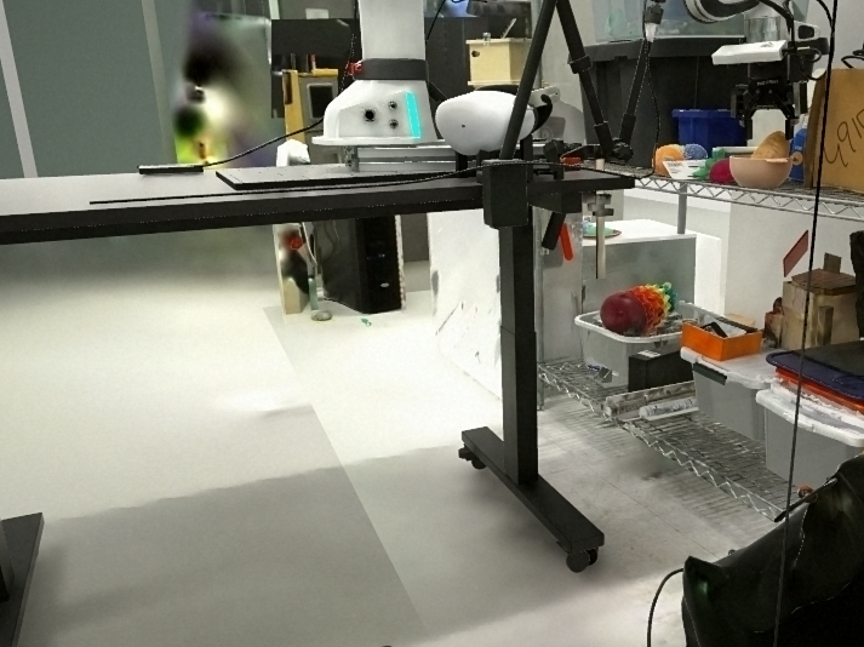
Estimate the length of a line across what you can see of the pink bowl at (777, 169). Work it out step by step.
Real size: about 11.0 cm
Opposite edges: (730, 171), (790, 171)
Apparent size = 790 - 730 = 60 px
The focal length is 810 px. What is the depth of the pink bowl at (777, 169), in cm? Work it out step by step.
Distance = focal length * real size / apparent size = 810 * 11.0 / 60 = 148.5 cm
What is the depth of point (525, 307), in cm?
166.7
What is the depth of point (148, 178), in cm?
147.3
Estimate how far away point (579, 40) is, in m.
1.26
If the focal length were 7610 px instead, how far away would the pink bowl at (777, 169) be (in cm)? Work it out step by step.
Distance = focal length * real size / apparent size = 7610 * 11.0 / 60 = 1395.2 cm
